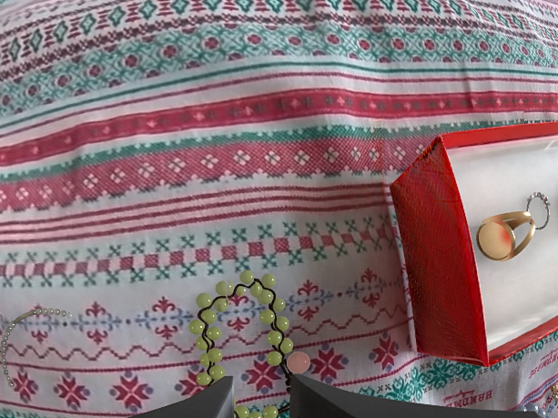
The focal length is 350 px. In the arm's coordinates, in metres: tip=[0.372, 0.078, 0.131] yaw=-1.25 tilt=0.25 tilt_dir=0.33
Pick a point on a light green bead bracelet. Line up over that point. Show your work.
Light green bead bracelet: pixel (299, 362)
Where the gripper would land: (255, 357)
Offset right in the image ≈ 0.017 m
Offset up in the image ≈ 0.001 m
Image right, in the arm's axes = (cos(yaw), sin(yaw)) = (cos(-1.25), sin(-1.25)) = (0.315, -0.949)
Image up, in the arm's axes = (-sin(yaw), cos(yaw)) = (0.949, 0.315)
Move = offset right · image right + offset up · image up = 0.017 · (0.315, -0.949) + 0.001 · (0.949, 0.315) = (0.006, -0.016) m
New position = tip + move = (0.372, 0.078) + (0.006, -0.016) = (0.378, 0.062) m
Distance to move = √(0.006² + (-0.016)²) = 0.017 m
Lined up already (within 0.02 m)? 0.017 < 0.02, so yes
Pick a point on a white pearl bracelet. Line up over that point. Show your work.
White pearl bracelet: pixel (63, 313)
Where the gripper would land: (255, 357)
Offset right in the image ≈ -0.085 m
Offset up in the image ≈ 0.016 m
Image right, in the arm's axes = (cos(yaw), sin(yaw)) = (cos(-1.25), sin(-1.25)) = (0.315, -0.949)
Image up, in the arm's axes = (-sin(yaw), cos(yaw)) = (0.949, 0.315)
Move = offset right · image right + offset up · image up = -0.085 · (0.315, -0.949) + 0.016 · (0.949, 0.315) = (-0.012, 0.086) m
New position = tip + move = (0.372, 0.078) + (-0.012, 0.086) = (0.360, 0.164) m
Distance to move = √((-0.012)² + 0.086²) = 0.087 m
Lined up already (within 0.02 m)? 0.087 ≥ 0.02, so no
